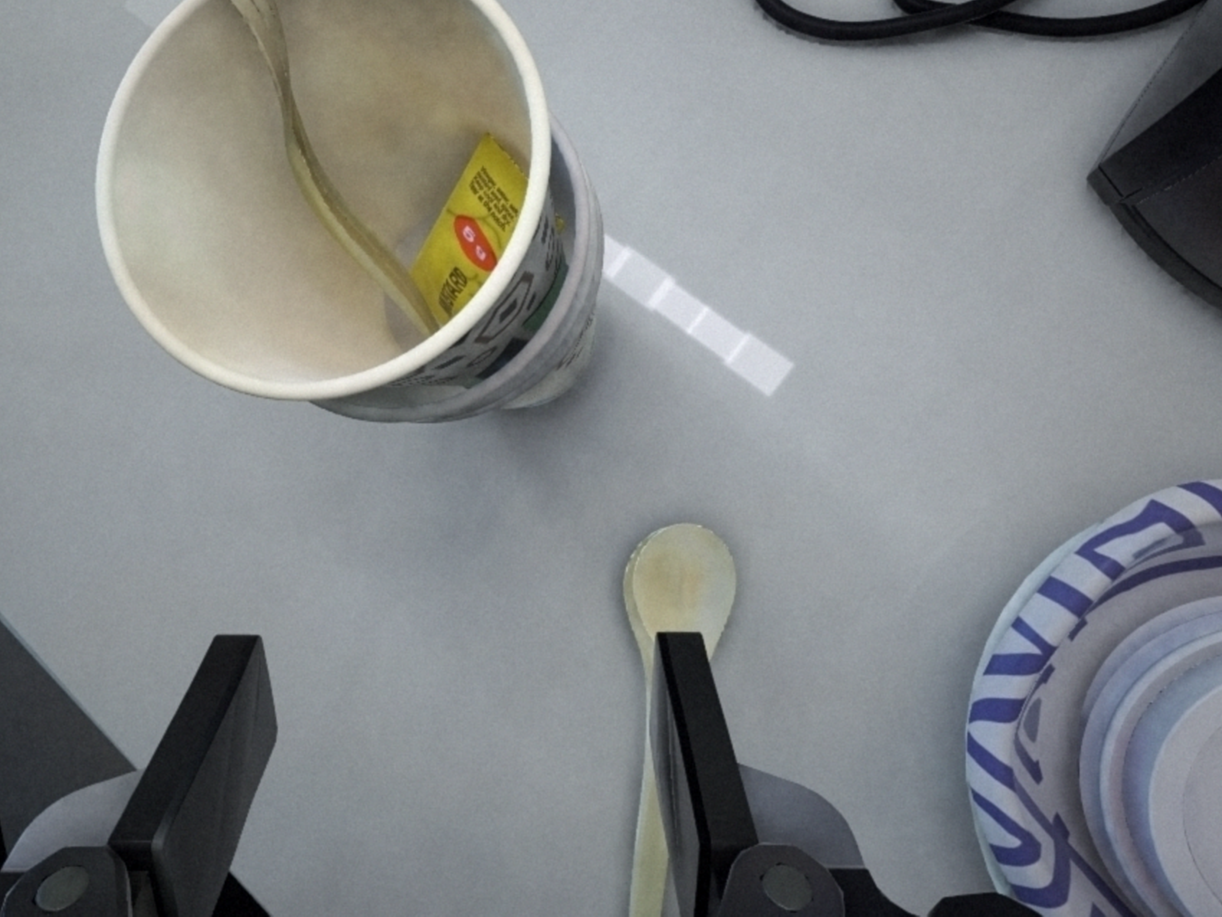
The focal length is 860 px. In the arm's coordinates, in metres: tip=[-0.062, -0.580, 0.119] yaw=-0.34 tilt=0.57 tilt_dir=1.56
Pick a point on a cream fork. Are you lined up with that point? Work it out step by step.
Cream fork: pixel (336, 219)
Going straight down, the gripper lands at: (601, 562)
Gap right in the picture ≈ -0.041 m
Gap up in the picture ≈ 0.087 m
Picture right, in the arm's axes = (cos(yaw), sin(yaw)) = (cos(-0.34), sin(-0.34)) = (0.943, -0.333)
Picture up, in the arm's axes = (-sin(yaw), cos(yaw)) = (0.333, 0.943)
Move = gap right × picture right + gap up × picture up = -0.041 × (0.943, -0.333) + 0.087 × (0.333, 0.943) = (-0.010, 0.096) m
New position = tip + move = (-0.062, -0.580) + (-0.010, 0.096) = (-0.072, -0.484) m
Length of the move = √((-0.010)² + 0.096²) = 0.097 m
Lined up (within 0.02 m)? 0.097 ≥ 0.02, so no
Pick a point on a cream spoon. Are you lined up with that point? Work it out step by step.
Cream spoon: pixel (693, 595)
Going straight down, the gripper lands at: (601, 562)
Gap right in the picture ≈ 0.032 m
Gap up in the picture ≈ -0.010 m
Picture right, in the arm's axes = (cos(yaw), sin(yaw)) = (cos(-0.34), sin(-0.34)) = (0.943, -0.333)
Picture up, in the arm's axes = (-sin(yaw), cos(yaw)) = (0.333, 0.943)
Move = gap right × picture right + gap up × picture up = 0.032 × (0.943, -0.333) + (-0.010) × (0.333, 0.943) = (0.027, -0.020) m
New position = tip + move = (-0.062, -0.580) + (0.027, -0.020) = (-0.035, -0.600) m
Length of the move = √(0.027² + (-0.020)²) = 0.034 m
Lined up (within 0.02 m)? 0.034 ≥ 0.02, so no
